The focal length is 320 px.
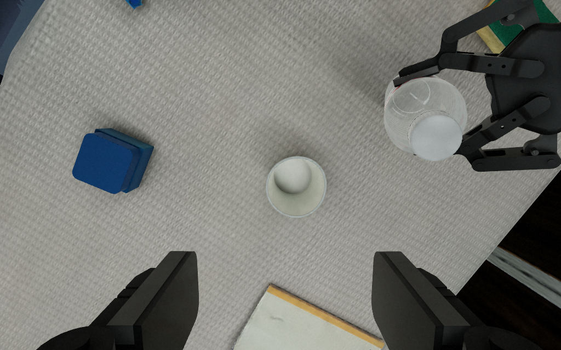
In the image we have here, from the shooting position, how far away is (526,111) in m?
0.237

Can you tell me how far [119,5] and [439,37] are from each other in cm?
41.3

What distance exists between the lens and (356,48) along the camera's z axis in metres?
0.413

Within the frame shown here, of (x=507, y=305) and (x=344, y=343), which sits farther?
(x=507, y=305)

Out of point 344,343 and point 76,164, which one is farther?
point 344,343

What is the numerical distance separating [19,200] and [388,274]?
0.530 metres

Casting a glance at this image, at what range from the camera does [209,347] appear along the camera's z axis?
1.598 ft

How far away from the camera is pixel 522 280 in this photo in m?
0.689

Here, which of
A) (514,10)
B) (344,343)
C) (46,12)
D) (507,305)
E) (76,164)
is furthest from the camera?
(507,305)

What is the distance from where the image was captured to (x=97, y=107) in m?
0.419

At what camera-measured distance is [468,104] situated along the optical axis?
430 mm

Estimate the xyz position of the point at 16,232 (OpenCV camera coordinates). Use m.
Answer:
(-0.375, 0.082, 0.447)

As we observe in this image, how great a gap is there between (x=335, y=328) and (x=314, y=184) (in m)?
0.233

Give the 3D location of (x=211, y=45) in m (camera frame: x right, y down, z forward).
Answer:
(-0.089, -0.169, 0.409)

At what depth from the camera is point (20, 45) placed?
1.332ft

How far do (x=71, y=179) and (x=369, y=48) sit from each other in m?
0.442

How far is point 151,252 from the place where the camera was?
0.457 m
